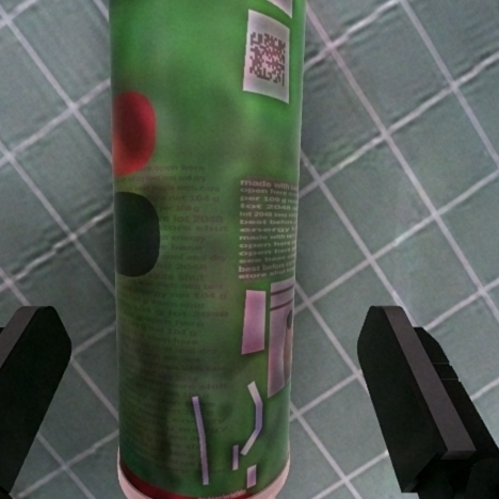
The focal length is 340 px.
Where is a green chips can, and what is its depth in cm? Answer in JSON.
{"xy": [231, 66], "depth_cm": 9.3}
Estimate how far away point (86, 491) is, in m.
0.182
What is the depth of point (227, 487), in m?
0.109
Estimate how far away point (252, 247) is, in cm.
10.2
